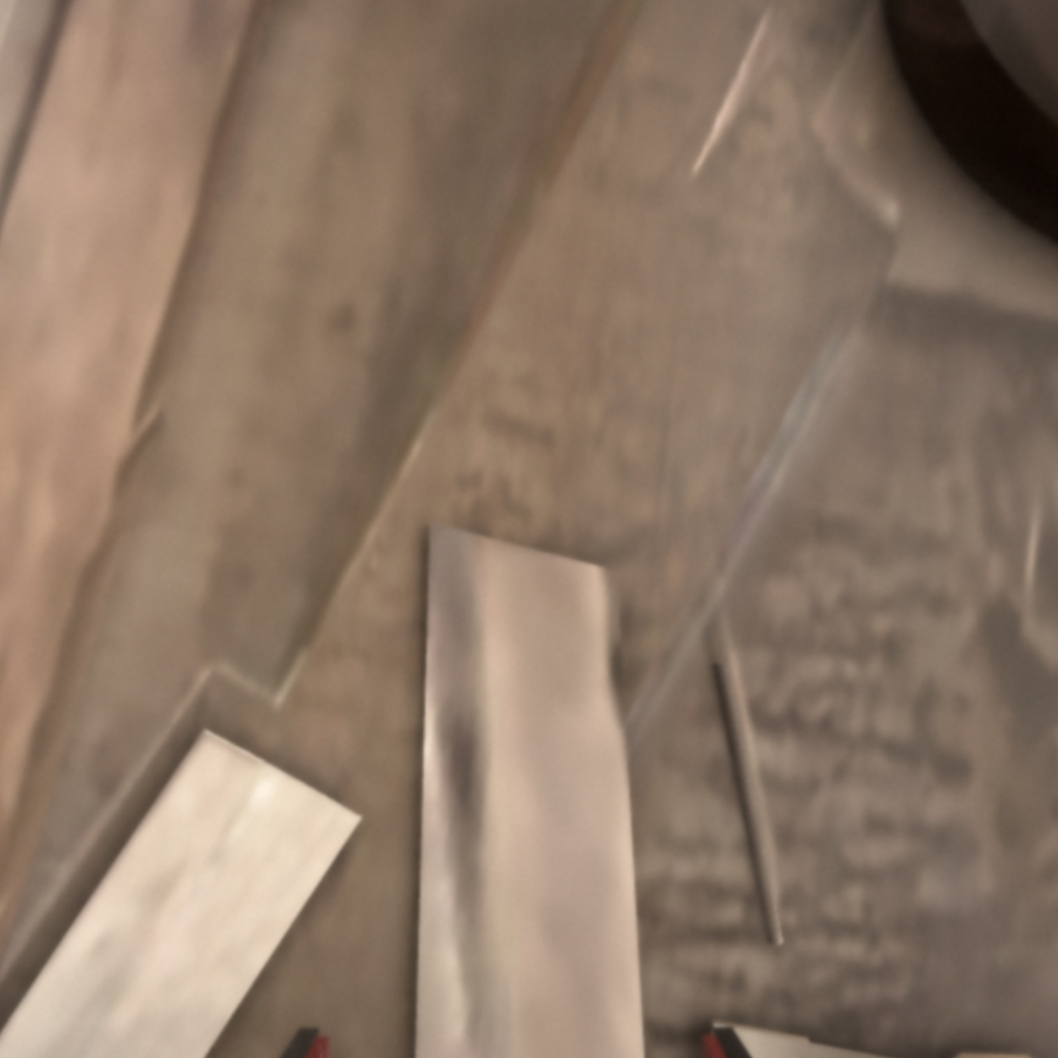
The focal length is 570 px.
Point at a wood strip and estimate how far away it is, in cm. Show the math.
Location: (546, 636)
Edges: (420, 864), (632, 864)
Span in pixels = 632 − 420 = 212 px
Physical span ≈ 6.3 cm
Depth = focal length × physical span ÷ span in pixels = 570 × 6.3 ÷ 212 = 16.9 cm
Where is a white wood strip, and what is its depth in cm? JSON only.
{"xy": [251, 837], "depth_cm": 17.1}
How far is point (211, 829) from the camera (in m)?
0.17
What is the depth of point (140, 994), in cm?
16.4
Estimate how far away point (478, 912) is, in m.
0.17
